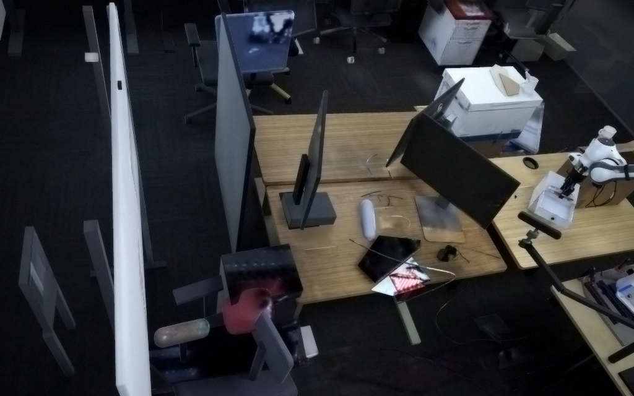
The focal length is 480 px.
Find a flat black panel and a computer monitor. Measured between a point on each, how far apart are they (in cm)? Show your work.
Flat black panel: pixel (384, 244), depth ≈ 222.4 cm
Computer monitor: pixel (459, 179), depth ≈ 219.8 cm
Offset across the image ≈ 45.4 cm
Depth offset = 222.4 − 219.8 = 2.6 cm
Straight-line distance = √(offset across the image² + depth offset²) = √(45.4² + 2.6²) = 45.5 cm
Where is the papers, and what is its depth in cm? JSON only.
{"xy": [386, 283], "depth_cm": 212.4}
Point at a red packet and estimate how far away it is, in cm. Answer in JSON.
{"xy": [410, 281], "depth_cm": 214.7}
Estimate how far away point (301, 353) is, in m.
2.574
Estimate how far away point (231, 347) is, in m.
2.038
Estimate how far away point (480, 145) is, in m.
3.009
